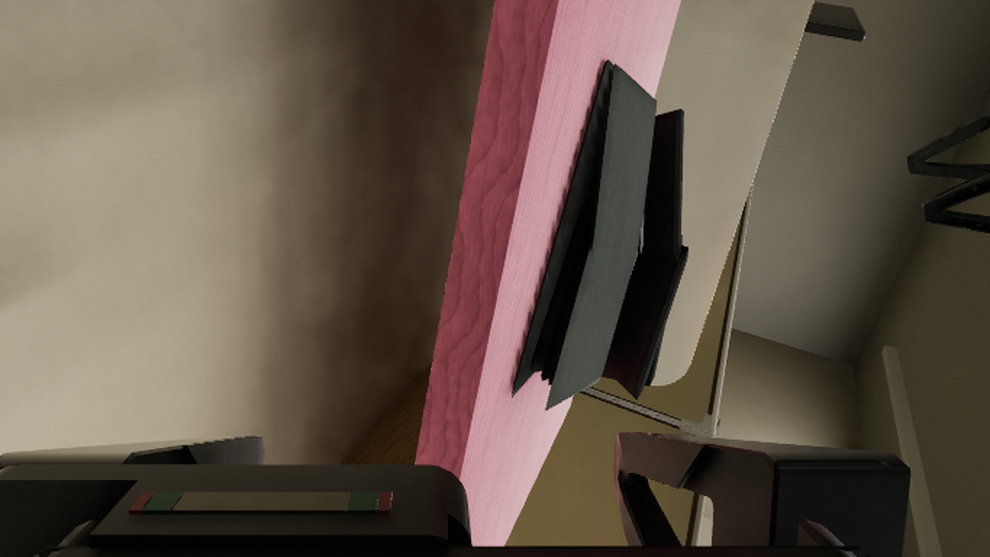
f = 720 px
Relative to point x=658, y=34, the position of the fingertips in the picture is lower.
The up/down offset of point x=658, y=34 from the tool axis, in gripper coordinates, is 15.3 cm up.
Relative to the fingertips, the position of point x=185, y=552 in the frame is lower.
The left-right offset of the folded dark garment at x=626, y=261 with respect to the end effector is 9.6 cm right.
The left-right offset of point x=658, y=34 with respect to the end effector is 14.2 cm right.
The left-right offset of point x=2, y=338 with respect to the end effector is 12.1 cm left.
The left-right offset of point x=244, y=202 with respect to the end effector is 7.7 cm left.
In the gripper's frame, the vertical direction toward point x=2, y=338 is up.
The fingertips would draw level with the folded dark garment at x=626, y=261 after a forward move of 18.6 cm.
